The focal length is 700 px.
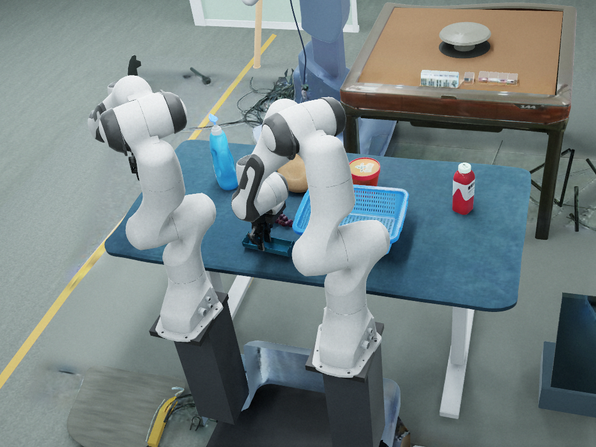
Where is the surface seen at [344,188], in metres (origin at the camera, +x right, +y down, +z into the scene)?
(0.113, -0.083, 1.696)

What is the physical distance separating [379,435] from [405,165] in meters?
0.987

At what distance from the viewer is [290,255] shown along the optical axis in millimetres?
2318

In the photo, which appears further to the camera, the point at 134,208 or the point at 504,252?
the point at 134,208

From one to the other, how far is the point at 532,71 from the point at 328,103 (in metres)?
1.687

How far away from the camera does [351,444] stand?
7.418 ft

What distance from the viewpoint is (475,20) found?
3.535 metres

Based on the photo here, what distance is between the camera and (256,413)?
265.5cm

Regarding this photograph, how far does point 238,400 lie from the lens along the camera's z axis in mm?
2447

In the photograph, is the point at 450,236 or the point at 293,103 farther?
the point at 450,236

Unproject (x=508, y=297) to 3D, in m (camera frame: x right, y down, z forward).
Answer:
(0.623, 0.219, 2.080)

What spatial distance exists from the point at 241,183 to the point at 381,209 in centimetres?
62.6

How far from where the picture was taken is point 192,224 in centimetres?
194.4

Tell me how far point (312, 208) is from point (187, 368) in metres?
0.864

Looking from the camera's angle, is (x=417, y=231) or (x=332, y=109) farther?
(x=417, y=231)

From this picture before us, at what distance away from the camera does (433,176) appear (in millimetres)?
2574

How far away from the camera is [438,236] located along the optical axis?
2320 millimetres

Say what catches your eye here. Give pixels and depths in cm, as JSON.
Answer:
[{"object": "blue detergent bottle", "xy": [226, 174], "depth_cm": 259.3}, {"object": "red bottle", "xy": [461, 180], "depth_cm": 230.4}]
